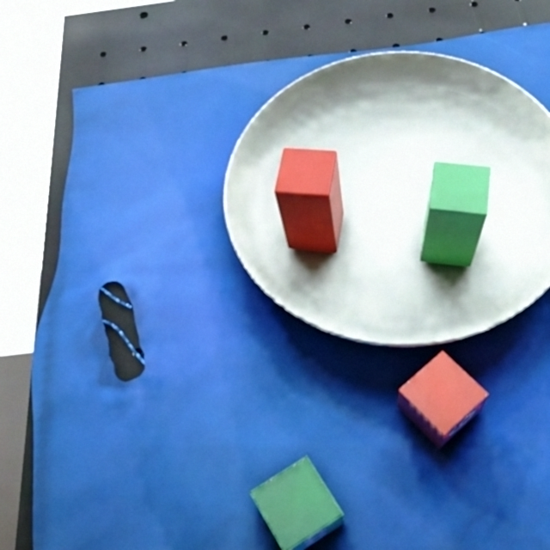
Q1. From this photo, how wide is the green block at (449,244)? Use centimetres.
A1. 3.3 cm

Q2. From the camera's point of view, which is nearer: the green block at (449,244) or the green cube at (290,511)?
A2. the green cube

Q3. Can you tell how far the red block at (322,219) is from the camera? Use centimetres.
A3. 40.0 cm

